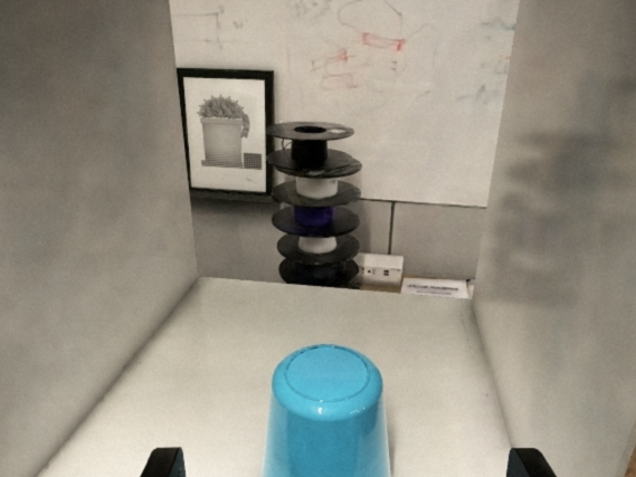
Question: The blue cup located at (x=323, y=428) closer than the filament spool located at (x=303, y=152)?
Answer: Yes.

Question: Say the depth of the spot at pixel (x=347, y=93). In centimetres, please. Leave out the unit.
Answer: 120.9

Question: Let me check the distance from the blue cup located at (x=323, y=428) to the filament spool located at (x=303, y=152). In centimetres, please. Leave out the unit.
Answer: 88.5

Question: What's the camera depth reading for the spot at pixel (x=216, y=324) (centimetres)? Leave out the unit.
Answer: 43.7

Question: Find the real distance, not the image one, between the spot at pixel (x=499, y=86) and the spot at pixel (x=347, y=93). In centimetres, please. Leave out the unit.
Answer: 36.2

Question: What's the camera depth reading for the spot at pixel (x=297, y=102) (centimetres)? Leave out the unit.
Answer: 124.2

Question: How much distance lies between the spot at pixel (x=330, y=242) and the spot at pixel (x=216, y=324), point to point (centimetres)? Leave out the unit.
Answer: 70.6

